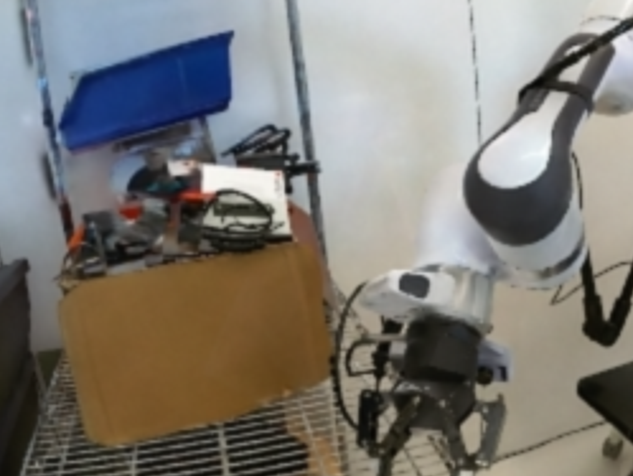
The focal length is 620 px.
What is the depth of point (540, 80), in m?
0.538
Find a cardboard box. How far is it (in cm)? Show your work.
Location: (250, 311)
Endpoints: (68, 363), (322, 312)
Span in pixels = sqrt((322 - 68)**2 + (363 - 312)**2) = 259 px
True span ~ 35.5 cm
Distance from the camera = focal length * true span / span in pixels = 620 * 35.5 / 259 = 85.0 cm
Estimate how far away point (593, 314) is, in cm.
71.5
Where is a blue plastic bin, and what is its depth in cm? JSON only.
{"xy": [110, 87], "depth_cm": 102.5}
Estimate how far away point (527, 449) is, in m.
1.705
